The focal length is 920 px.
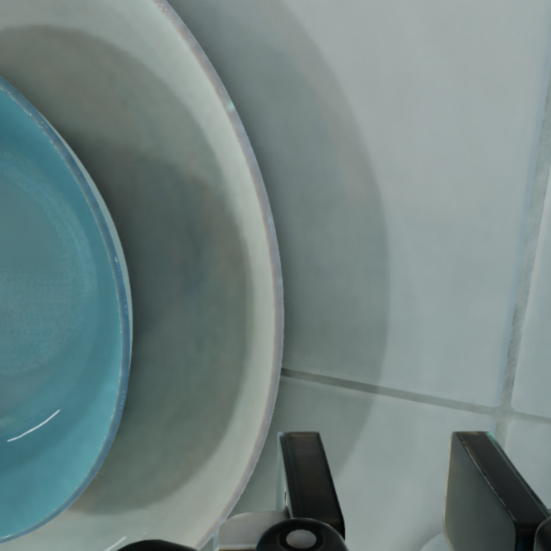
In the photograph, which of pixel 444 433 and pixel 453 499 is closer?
pixel 453 499

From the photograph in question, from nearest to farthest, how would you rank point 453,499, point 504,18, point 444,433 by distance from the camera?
point 453,499 → point 504,18 → point 444,433

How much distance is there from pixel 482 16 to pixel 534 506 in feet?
0.44

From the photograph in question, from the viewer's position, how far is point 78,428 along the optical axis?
268 mm

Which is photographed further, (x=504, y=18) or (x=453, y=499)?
(x=504, y=18)

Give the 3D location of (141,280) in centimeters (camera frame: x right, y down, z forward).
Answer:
(-3.9, 0.2, 27.0)

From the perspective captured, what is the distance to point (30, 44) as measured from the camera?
265mm

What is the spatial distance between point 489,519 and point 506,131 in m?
0.12

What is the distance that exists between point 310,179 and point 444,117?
3.9 centimetres

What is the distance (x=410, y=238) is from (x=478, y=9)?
0.190 feet

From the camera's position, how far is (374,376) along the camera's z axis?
0.26 m

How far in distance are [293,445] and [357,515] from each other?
12.1 centimetres

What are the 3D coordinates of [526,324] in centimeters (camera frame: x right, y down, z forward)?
(6.5, 1.3, 24.2)

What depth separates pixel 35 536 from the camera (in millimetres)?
297

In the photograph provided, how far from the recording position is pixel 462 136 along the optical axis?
238 mm

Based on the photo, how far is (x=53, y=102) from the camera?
268 mm

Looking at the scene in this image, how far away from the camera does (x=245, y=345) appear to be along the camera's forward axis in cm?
25.3

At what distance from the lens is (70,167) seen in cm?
21.9

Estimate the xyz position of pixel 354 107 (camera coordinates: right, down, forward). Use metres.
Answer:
(0.020, -0.043, 0.246)

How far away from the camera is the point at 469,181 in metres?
0.24

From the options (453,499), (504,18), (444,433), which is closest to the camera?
(453,499)

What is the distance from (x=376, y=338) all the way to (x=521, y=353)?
0.128ft
